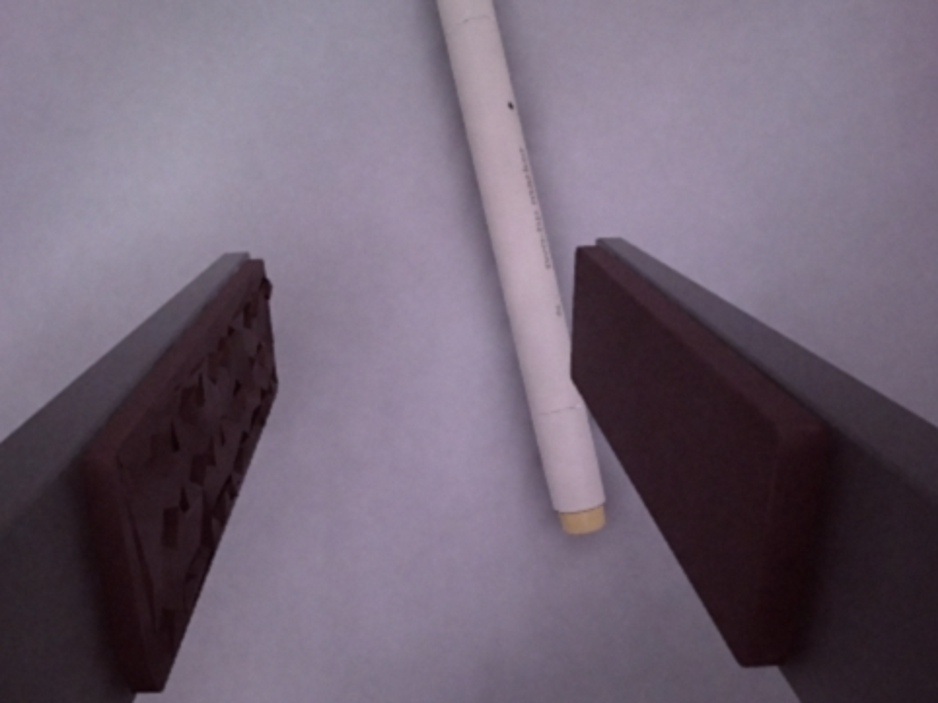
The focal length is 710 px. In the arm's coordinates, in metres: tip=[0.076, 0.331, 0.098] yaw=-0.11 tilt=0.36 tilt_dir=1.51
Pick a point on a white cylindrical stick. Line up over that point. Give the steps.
White cylindrical stick: at (493, 100)
Going straight down, the gripper lands at: (423, 330)
Gap right in the picture ≈ 0.018 m
Gap up in the picture ≈ 0.050 m
Picture right, in the arm's axes = (cos(yaw), sin(yaw)) = (cos(-0.11), sin(-0.11)) = (0.994, -0.110)
Picture up, in the arm's axes = (-sin(yaw), cos(yaw)) = (0.110, 0.994)
Move = gap right * picture right + gap up * picture up = 0.018 * (0.994, -0.110) + 0.050 * (0.110, 0.994) = (0.023, 0.048) m
Target = tip + move = (0.076, 0.331) + (0.023, 0.048) = (0.099, 0.379) m
Length of the move = sqrt(0.023^2 + 0.048^2) = 0.053 m
Lined up before the move (within 0.02 m)? 0.053 >= 0.02, so no
